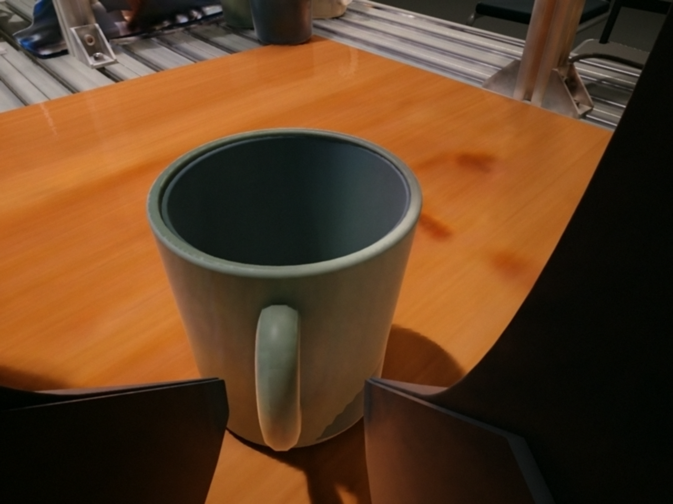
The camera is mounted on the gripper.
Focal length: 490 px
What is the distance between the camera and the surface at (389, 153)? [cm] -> About 16.2 centimeters.
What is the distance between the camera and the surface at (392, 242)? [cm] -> About 12.6 centimeters.
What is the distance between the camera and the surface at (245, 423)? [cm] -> About 17.4 centimeters.
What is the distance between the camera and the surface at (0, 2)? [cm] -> About 74.5 centimeters.
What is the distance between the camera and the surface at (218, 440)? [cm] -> About 10.8 centimeters.
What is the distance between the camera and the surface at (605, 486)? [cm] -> About 2.0 centimeters.
